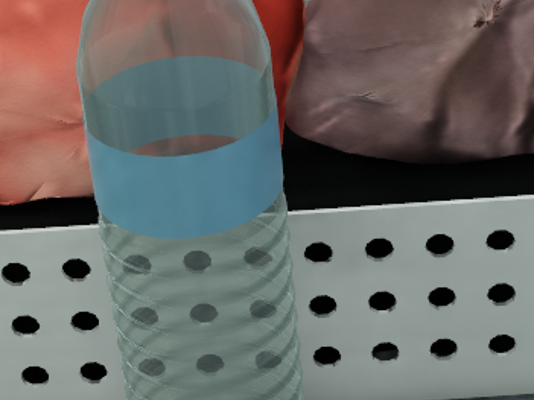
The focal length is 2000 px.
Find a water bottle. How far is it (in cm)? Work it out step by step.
Position in the image: (224, 219)
Edges: (100, 238), (287, 215)
Apparent size = √((287 − 100)² + (238 − 215)²) = 188 px
True size ≈ 5.6 cm
Distance from the camera = focal length × true size ÷ apparent size = 2000 × 5.6 ÷ 188 = 59.6 cm
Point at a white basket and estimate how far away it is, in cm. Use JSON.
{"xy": [402, 326], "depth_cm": 67.7}
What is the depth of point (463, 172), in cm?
66.9
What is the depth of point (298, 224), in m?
0.652
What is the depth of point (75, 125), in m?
0.644
